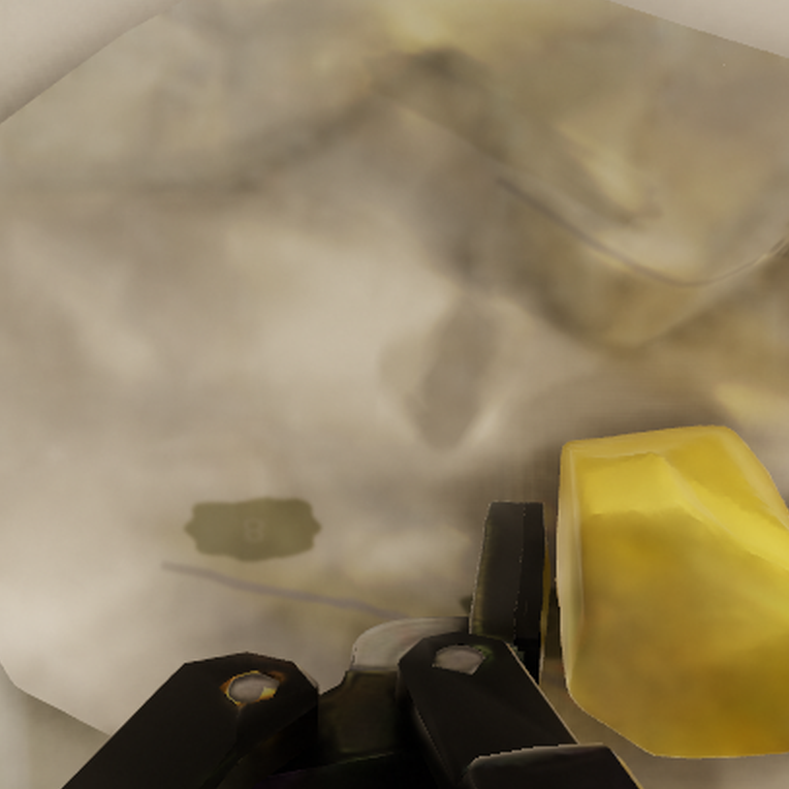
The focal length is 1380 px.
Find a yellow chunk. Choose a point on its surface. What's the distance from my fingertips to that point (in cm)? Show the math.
Where the fingertips would meet: pixel (685, 569), depth ≈ 17.1 cm
Yellow chunk: pixel (696, 646), depth ≈ 15.2 cm
Ahead = object depth − fingertip depth = 15.2 − 17.1 = -1.9 cm
Right of the fingertips ≈ -0.2 cm
Down from the fingertips ≈ 0.7 cm
Straight-line distance = √(ahead² + right² + down²) = √((-1.9)² + (-0.2)² + 0.7²) = 2.0 cm
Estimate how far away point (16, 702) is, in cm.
19.0
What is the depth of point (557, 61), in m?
0.14
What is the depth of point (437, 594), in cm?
18.3
